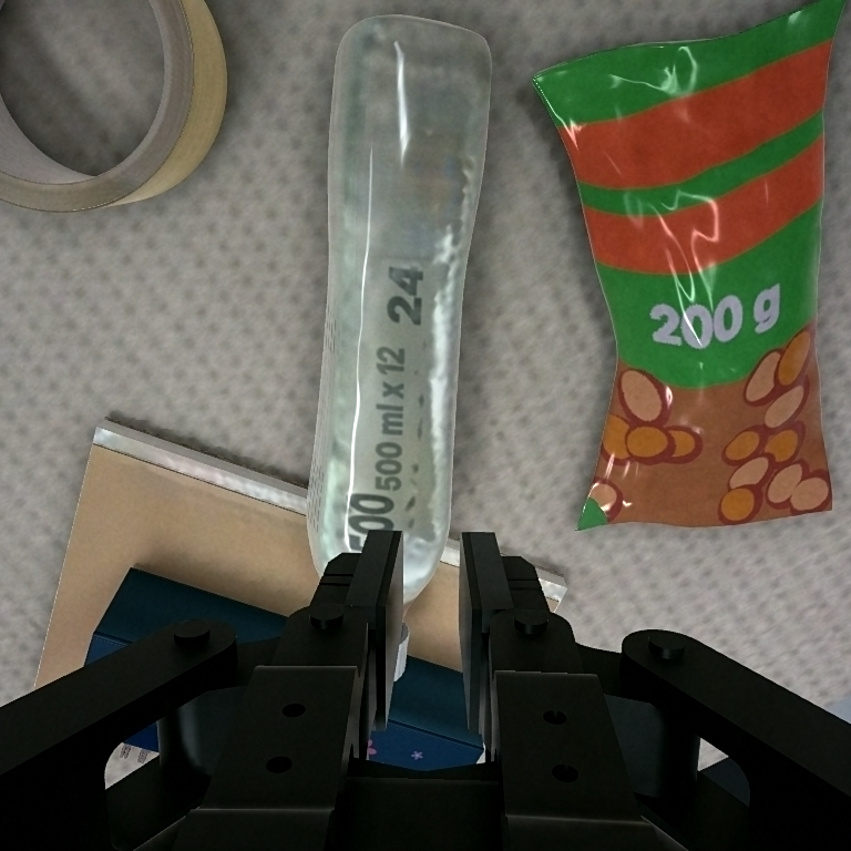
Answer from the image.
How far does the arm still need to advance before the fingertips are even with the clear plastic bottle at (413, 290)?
116 millimeters

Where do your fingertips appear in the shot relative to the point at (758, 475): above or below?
below

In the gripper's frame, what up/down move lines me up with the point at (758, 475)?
down: 26 millimeters

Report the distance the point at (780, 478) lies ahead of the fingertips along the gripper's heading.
172 millimeters

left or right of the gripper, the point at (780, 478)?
right

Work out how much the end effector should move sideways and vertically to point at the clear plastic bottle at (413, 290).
left: 8 millimeters / up: 52 millimeters

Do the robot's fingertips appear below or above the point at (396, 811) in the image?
above

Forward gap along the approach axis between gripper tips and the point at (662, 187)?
139 millimeters

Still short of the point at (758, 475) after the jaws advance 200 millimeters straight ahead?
no

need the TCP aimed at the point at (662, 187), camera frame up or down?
up

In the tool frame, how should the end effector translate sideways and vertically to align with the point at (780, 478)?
right: 143 millimeters / down: 28 millimeters

